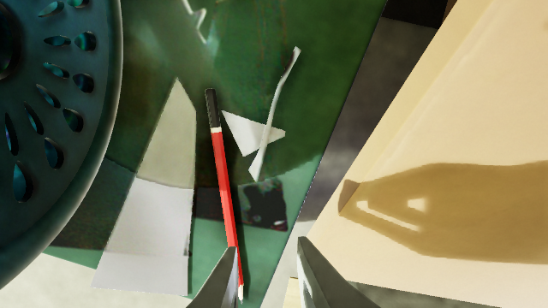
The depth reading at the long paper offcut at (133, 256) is 0.21m.
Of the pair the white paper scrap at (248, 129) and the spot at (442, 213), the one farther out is the white paper scrap at (248, 129).
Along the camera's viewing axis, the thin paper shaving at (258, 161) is 0.20m out.
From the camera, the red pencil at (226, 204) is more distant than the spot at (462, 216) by 0.05m.
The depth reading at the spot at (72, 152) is 0.15m.
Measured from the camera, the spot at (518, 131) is 0.11m away.
